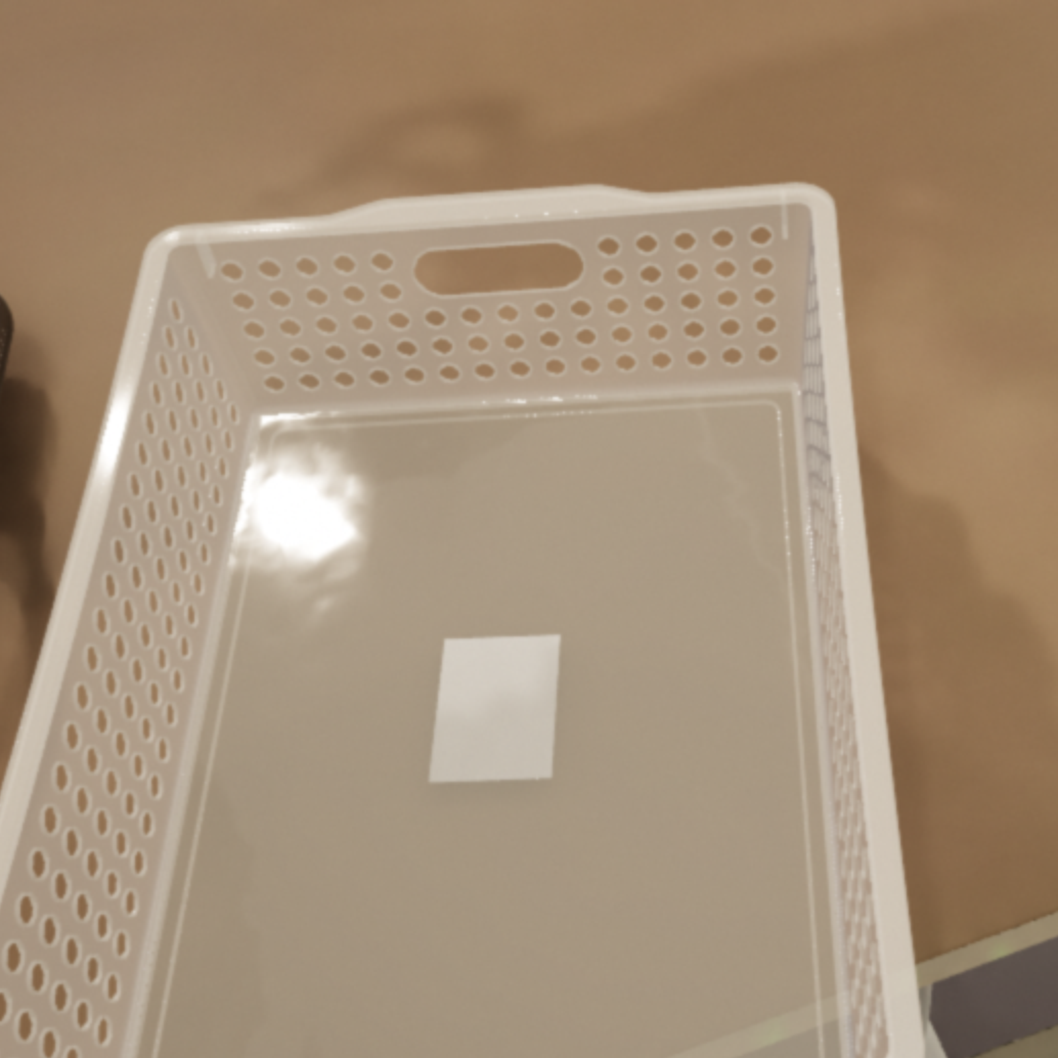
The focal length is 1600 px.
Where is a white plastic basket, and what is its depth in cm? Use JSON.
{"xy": [463, 825], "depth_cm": 45.2}
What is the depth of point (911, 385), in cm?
55.0
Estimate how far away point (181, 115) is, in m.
0.663
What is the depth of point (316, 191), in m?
0.629
